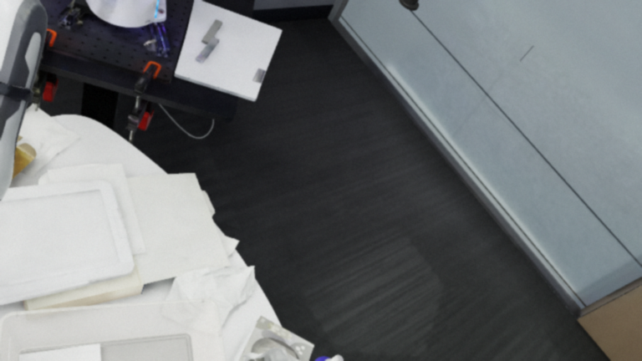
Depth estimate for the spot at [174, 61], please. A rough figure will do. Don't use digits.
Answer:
one hundred twenty centimetres
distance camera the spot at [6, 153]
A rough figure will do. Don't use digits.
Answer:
sixty-one centimetres
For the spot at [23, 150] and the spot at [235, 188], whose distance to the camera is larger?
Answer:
the spot at [235, 188]
